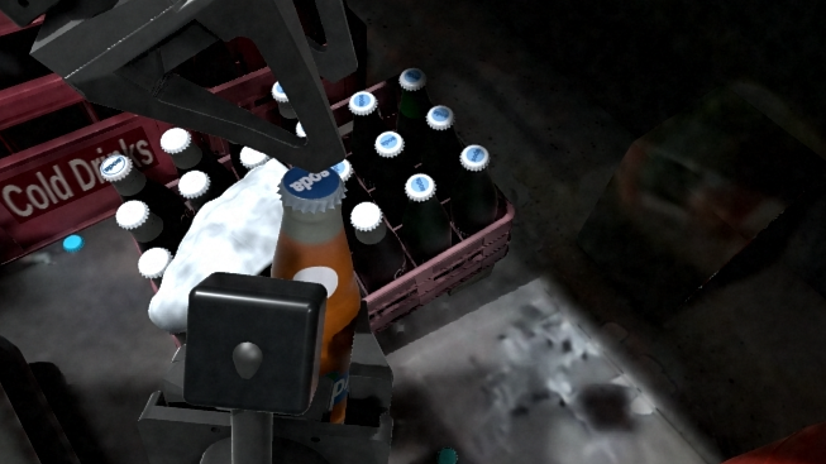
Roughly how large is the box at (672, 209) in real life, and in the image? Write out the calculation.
Physical size ≈ 29.0 cm
Edge pixels: (605, 271), (771, 119)
Size in the image = √((771 - 605)² + (271 - 119)²) = 225 px
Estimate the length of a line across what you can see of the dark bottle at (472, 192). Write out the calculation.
Physical size ≈ 4.9 cm
Edge pixels: (451, 192), (497, 192)
Size in the image = 497 - 451 = 46 px
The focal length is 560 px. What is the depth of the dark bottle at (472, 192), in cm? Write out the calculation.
Distance from the camera = focal length · physical size / size in the image = 560 · 4.9 / 46 = 59.7 cm
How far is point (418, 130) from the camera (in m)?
0.66
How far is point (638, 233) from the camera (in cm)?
73.1
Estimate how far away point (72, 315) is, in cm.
68.3
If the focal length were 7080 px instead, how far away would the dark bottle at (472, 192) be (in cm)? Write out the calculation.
Distance from the camera = focal length · physical size / size in the image = 7080 · 4.9 / 46 = 754.2 cm
